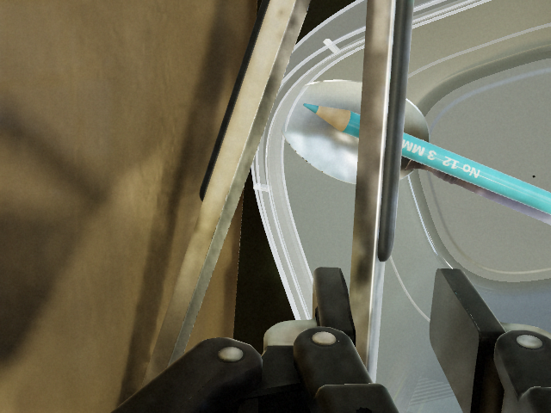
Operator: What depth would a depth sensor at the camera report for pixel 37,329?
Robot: Approximately 19.7cm
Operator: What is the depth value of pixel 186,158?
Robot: Approximately 26.4cm
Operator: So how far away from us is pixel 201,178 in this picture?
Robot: Approximately 28.1cm
